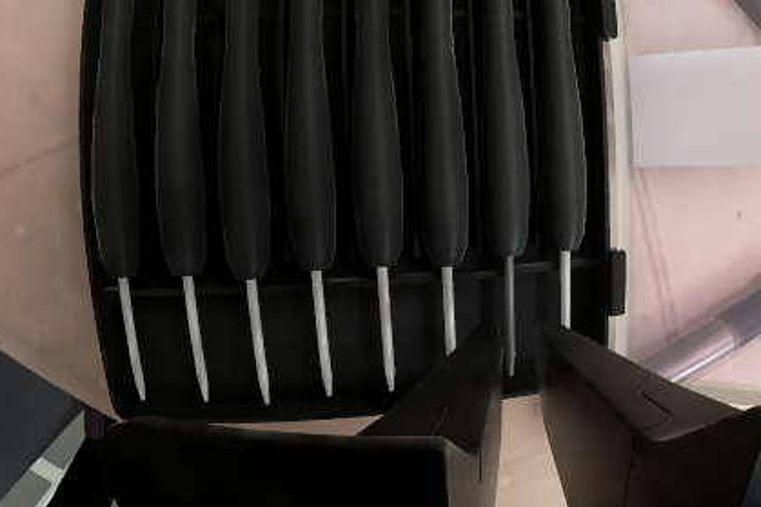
hand-cam up/down offset from the gripper's centerline to the red ended small screwdriver at (562, 166) (cm; positive means up)	3.5
hand-cam up/down offset from the gripper's centerline to the small black screwdriver at (498, 84) (cm; positive means up)	5.2
hand-cam up/down offset from the gripper's centerline to the small screwdriver at (440, 233) (cm; count up as positive)	2.2
